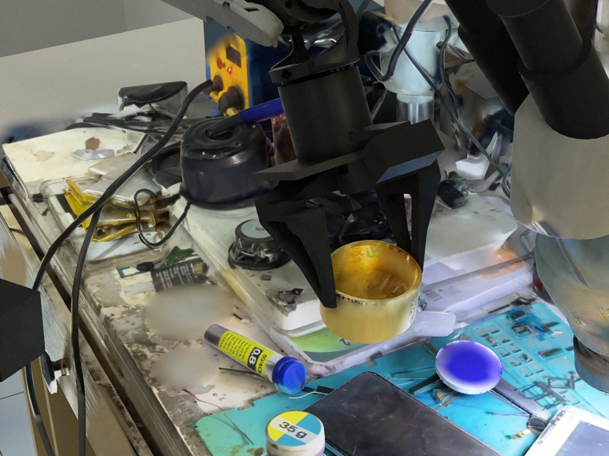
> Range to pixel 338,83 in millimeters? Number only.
819
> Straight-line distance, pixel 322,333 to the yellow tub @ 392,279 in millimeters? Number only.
94
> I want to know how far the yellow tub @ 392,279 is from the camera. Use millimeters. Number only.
895
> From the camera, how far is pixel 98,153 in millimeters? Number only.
1240
